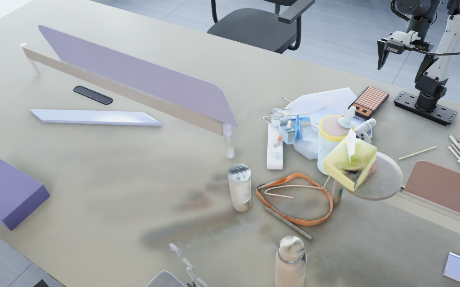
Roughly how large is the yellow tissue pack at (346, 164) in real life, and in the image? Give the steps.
Physical size: about 12.6 cm
Endpoints: (335, 179), (364, 141)
Size in pixels = sqrt((364 - 335)^2 + (179 - 141)^2) = 48 px
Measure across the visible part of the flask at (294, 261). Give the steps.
Physical size: about 6.6 cm
Endpoints: (275, 261), (306, 261)
Size in pixels = 306 - 275 = 31 px
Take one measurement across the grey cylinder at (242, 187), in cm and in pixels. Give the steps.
Physical size: about 5.8 cm
Endpoints: (230, 188), (251, 187)
Size in pixels = sqrt((251 - 230)^2 + (188 - 187)^2) = 21 px
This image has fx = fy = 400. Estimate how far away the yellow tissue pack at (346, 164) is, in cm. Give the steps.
Depth = focal length * physical size / size in pixels = 400 * 12.6 / 48 = 105.0 cm
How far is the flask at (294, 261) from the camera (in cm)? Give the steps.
Depth = focal length * physical size / size in pixels = 400 * 6.6 / 31 = 85.2 cm
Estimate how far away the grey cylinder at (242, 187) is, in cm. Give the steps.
Depth = focal length * physical size / size in pixels = 400 * 5.8 / 21 = 110.5 cm
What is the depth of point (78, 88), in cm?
163.6
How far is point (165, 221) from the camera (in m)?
1.161
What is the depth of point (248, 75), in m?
1.617
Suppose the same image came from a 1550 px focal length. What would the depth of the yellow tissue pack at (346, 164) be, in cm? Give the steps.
Depth = focal length * physical size / size in pixels = 1550 * 12.6 / 48 = 406.9 cm
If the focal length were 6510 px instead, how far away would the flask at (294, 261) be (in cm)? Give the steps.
Depth = focal length * physical size / size in pixels = 6510 * 6.6 / 31 = 1386.0 cm
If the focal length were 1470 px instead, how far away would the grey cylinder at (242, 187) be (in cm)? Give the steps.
Depth = focal length * physical size / size in pixels = 1470 * 5.8 / 21 = 406.0 cm
